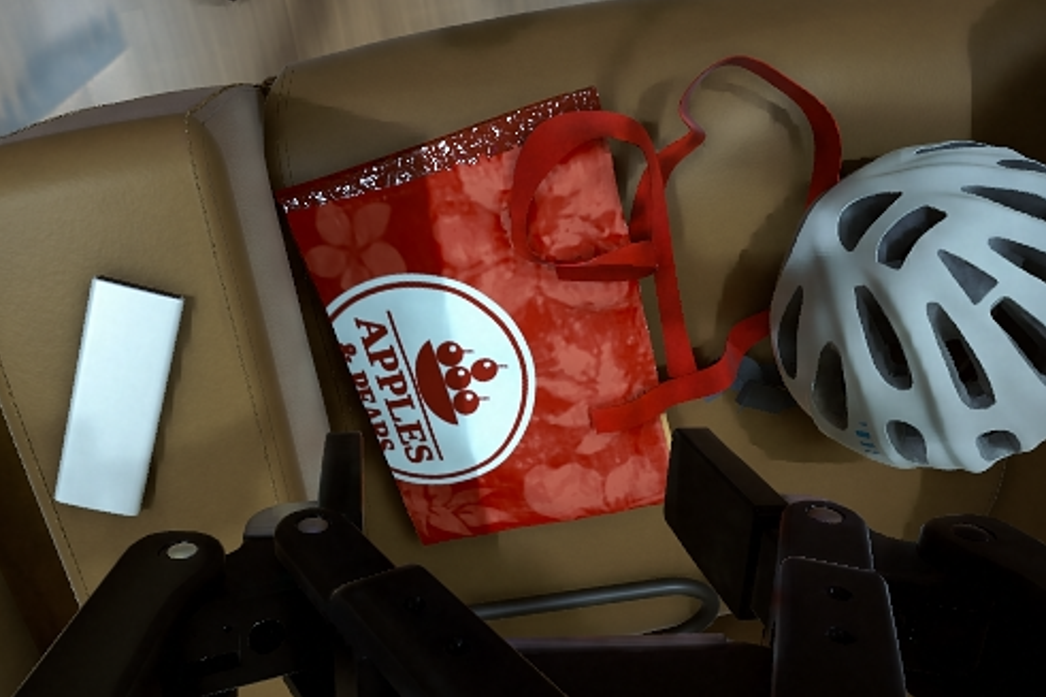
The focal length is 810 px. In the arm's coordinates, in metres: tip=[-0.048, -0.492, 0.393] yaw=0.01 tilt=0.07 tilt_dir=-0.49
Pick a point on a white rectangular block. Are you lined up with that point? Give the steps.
White rectangular block: at (105, 446)
Where the gripper would land: (385, 206)
Error right in the image ≈ -0.125 m
Error up in the image ≈ -0.057 m
Image right, in the arm's axes = (cos(yaw), sin(yaw)) = (cos(0.01), sin(0.01)) = (1.000, 0.010)
Image up, in the arm's axes = (-sin(yaw), cos(yaw)) = (-0.010, 1.000)
Move = error right · image right + error up · image up = -0.125 · (1.000, 0.010) + (-0.057) · (-0.010, 1.000) = (-0.124, -0.058) m
Goal = tip + move = (-0.048, -0.492) + (-0.124, -0.058) = (-0.172, -0.550) m
Length of the move = √((-0.124)² + (-0.058)²) = 0.137 m
Lined up (within 0.02 m)? 0.137 ≥ 0.02, so no
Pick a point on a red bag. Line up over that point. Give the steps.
Red bag: at (482, 316)
Where the gripper would land: (385, 206)
Error right in the image ≈ 0.062 m
Error up in the image ≈ -0.071 m
Image right, in the arm's axes = (cos(yaw), sin(yaw)) = (cos(0.01), sin(0.01)) = (1.000, 0.010)
Image up, in the arm's axes = (-sin(yaw), cos(yaw)) = (-0.010, 1.000)
Move = error right · image right + error up · image up = 0.062 · (1.000, 0.010) + (-0.071) · (-0.010, 1.000) = (0.063, -0.070) m
Goal = tip + move = (-0.048, -0.492) + (0.063, -0.070) = (0.015, -0.562) m
Length of the move = √(0.063² + (-0.070)²) = 0.094 m
Already lined up (within 0.02 m)? 0.094 ≥ 0.02, so no
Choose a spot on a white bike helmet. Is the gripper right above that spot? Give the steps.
White bike helmet: at (825, 344)
Where the gripper would land: (385, 206)
Error right in the image ≈ 0.272 m
Error up in the image ≈ -0.081 m
Image right, in the arm's axes = (cos(yaw), sin(yaw)) = (cos(0.01), sin(0.01)) = (1.000, 0.010)
Image up, in the arm's axes = (-sin(yaw), cos(yaw)) = (-0.010, 1.000)
Move = error right · image right + error up · image up = 0.272 · (1.000, 0.010) + (-0.081) · (-0.010, 1.000) = (0.273, -0.078) m
Goal = tip + move = (-0.048, -0.492) + (0.273, -0.078) = (0.225, -0.570) m
Length of the move = √(0.273² + (-0.078)²) = 0.284 m
Lined up (within 0.02 m)? 0.284 ≥ 0.02, so no
